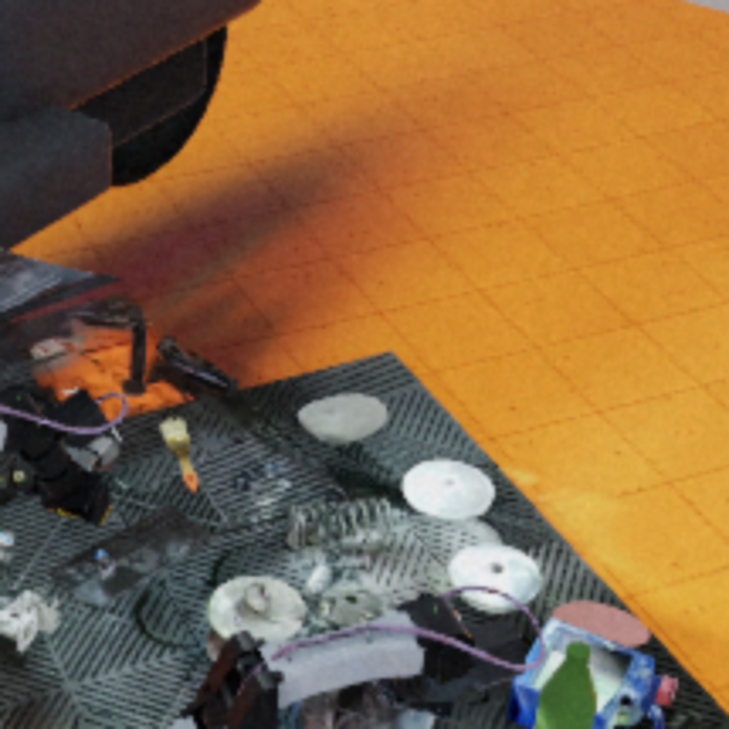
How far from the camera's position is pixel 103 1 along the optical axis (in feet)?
8.819

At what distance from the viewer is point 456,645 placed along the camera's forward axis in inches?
71.45

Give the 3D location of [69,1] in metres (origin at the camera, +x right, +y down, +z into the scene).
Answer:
(-0.472, -0.581, 2.614)

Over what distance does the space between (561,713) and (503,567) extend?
43.7cm

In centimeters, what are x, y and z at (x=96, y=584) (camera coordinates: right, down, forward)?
(-38.5, 31.8, 232.5)

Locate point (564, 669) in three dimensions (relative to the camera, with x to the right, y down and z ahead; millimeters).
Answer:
(234, 359, 1943)

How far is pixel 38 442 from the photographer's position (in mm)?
2169

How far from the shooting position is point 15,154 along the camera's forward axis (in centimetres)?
252.7

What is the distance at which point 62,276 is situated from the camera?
237.3cm

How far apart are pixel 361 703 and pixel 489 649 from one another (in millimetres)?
325

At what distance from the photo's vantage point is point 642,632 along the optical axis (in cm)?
233.6

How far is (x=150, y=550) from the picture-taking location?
239.3cm

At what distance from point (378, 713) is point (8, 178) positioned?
0.997m

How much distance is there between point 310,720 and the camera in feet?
6.963

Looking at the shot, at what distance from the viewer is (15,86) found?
101.65 inches
